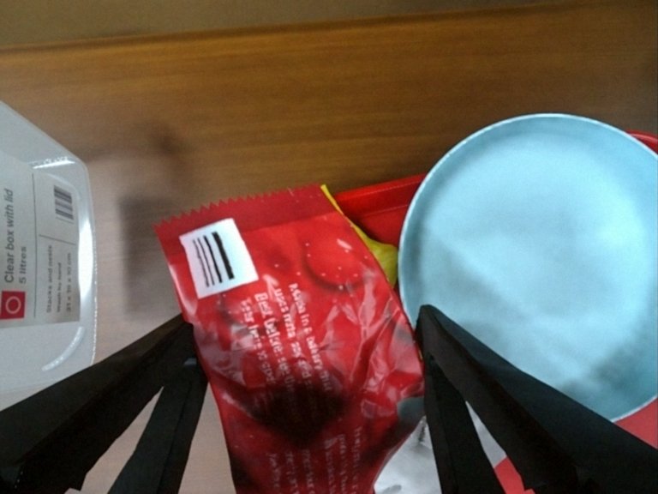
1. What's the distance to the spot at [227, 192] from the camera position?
229 mm
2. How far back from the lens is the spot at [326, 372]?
82 mm
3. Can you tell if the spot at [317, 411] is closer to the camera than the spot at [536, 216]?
yep
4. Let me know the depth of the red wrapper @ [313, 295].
83 mm
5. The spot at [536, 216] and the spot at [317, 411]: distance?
197 mm
